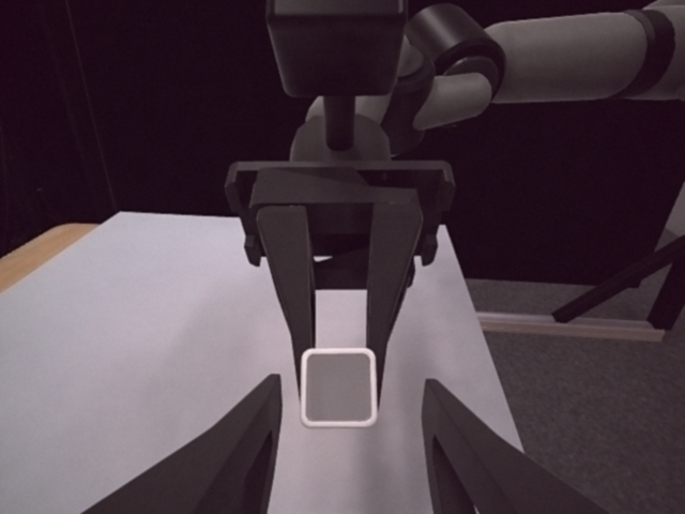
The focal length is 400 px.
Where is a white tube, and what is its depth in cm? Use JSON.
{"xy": [353, 384], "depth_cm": 11.8}
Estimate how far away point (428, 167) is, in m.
0.179
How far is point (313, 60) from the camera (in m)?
0.133
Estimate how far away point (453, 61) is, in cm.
25.4
